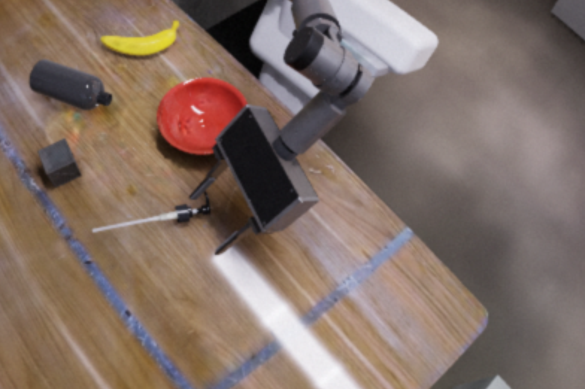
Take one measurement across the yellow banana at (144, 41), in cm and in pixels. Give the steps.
Real size ≈ 14.0 cm
Endpoints: (109, 49), (176, 35)
Size in pixels = √((176 - 109)² + (49 - 35)²) = 68 px
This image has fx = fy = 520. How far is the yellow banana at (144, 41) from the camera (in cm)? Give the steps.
Depth = focal length × real size / size in pixels = 520 × 14.0 / 68 = 107.1 cm
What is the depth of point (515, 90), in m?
2.128
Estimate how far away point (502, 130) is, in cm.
202.2
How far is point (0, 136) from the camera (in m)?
0.947
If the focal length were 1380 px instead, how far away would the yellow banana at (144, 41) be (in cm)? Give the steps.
Depth = focal length × real size / size in pixels = 1380 × 14.0 / 68 = 284.1 cm
